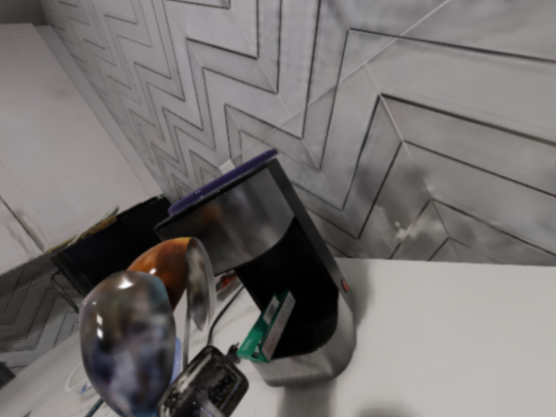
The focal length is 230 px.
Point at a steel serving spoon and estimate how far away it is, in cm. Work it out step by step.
Pixel: (121, 353)
Edges: (81, 357), (174, 357)
Span in the image = 174 − 81 = 93 px
Actual span ≈ 5.5 cm
Depth = focal length × actual span ÷ span in the image = 230 × 5.5 ÷ 93 = 13.6 cm
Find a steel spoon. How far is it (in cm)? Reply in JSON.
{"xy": [199, 267], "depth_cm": 14.2}
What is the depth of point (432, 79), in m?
0.241
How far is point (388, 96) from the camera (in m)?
0.276
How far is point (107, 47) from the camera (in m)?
0.760
